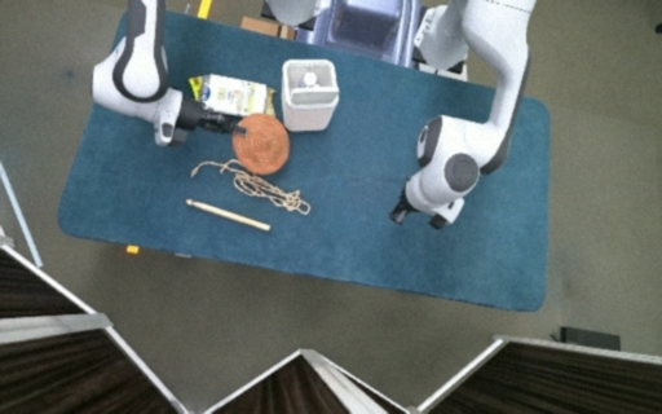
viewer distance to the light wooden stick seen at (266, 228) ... 116 cm.
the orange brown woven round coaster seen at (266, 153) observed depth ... 111 cm.
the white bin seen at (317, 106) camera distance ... 110 cm.
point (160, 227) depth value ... 113 cm.
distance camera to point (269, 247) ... 117 cm.
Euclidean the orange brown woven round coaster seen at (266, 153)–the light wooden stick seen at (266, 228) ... 21 cm.
